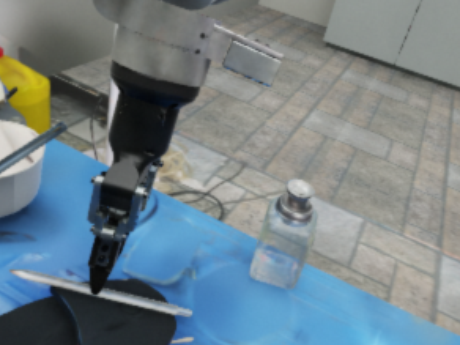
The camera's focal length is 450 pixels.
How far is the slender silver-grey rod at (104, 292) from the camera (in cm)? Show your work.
Real size ≈ 16.2 cm
Edge pixels: (9, 270), (192, 313)
Size in the image = √((192 - 9)² + (313 - 270)²) = 188 px
Distance = focal length × real size / size in the image = 450 × 16.2 / 188 = 38.8 cm
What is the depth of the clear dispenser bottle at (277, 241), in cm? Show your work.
Real size ≈ 5.4 cm
Edge pixels: (258, 236), (310, 252)
Size in the image = √((310 - 258)² + (252 - 236)²) = 54 px
Distance = focal length × real size / size in the image = 450 × 5.4 / 54 = 45.0 cm
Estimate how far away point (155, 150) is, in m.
0.35
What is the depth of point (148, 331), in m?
0.38
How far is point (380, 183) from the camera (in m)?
1.61
